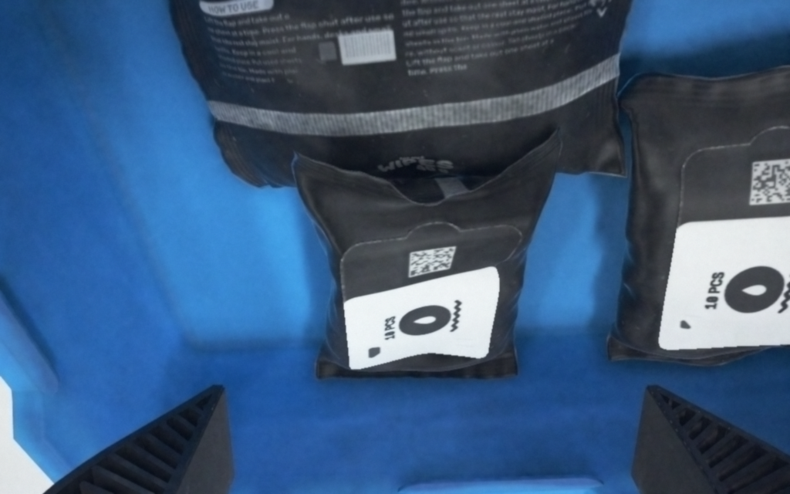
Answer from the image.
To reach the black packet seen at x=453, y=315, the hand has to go right.
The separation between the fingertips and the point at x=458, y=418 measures 9.9 cm.
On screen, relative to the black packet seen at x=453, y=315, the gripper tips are lower.
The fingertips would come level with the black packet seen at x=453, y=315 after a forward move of 5.7 cm.
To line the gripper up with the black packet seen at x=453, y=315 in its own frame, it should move 1.2 cm to the right and 1.1 cm down.
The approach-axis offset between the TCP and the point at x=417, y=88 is 2.1 cm.
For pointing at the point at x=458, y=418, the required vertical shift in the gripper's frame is down.
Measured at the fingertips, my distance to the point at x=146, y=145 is 12.8 cm.
